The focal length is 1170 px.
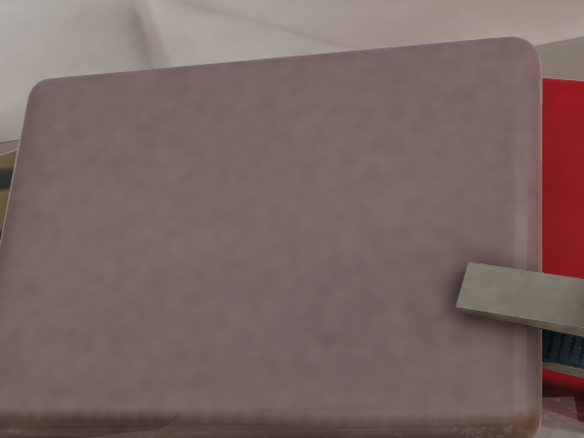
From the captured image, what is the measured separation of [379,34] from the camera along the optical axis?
0.624 m

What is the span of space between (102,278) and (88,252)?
16 millimetres

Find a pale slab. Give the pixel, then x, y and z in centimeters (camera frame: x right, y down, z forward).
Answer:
[327, 250], at (1.5, 1.3, 49.2)

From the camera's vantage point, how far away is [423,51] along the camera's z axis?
1.758 feet

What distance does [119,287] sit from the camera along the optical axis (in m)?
0.504

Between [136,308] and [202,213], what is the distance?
5.2 cm

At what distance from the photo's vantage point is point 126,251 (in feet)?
1.681

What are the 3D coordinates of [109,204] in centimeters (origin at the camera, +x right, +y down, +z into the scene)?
(-8.3, -0.7, 52.8)

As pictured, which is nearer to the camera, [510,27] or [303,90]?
[303,90]

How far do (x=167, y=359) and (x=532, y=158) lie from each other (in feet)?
0.574

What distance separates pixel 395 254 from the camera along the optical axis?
48.5 centimetres

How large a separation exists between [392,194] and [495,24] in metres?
0.167

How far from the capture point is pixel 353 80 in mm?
536

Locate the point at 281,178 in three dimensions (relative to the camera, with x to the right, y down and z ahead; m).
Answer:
(-0.005, -0.018, 0.516)

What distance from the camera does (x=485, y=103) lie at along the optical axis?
0.514m

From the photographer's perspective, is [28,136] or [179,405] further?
[28,136]

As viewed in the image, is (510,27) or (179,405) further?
(510,27)

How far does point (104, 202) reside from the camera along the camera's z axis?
0.529m
